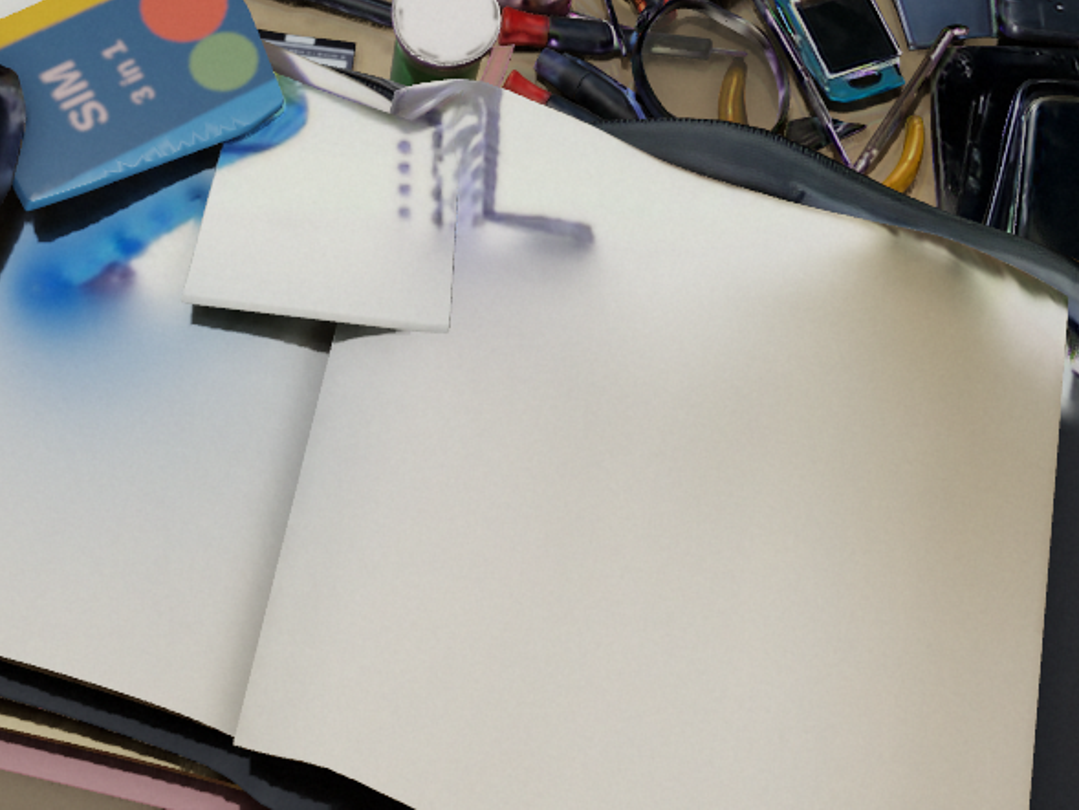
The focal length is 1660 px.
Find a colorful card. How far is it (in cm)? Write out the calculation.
Pixel: (163, 32)
Edges: (25, 116), (252, 17)
Size in the image = sqrt((252 - 25)^2 + (116 - 17)^2) = 248 px
Physical size ≈ 6.2 cm
Depth = focal length * physical size / size in the image = 1660 * 6.2 / 248 = 41.5 cm
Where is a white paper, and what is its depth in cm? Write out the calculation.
Pixel: (345, 176)
Edges: (210, 188), (456, 212)
Size in the image = sqrt((456 - 210)^2 + (212 - 188)^2) = 247 px
Physical size ≈ 6.1 cm
Depth = focal length * physical size / size in the image = 1660 * 6.1 / 247 = 41.0 cm
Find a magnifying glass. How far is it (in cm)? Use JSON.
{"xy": [726, 59], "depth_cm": 64.1}
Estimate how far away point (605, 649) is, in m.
0.382
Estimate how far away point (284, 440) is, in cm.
41.2
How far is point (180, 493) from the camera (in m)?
0.398
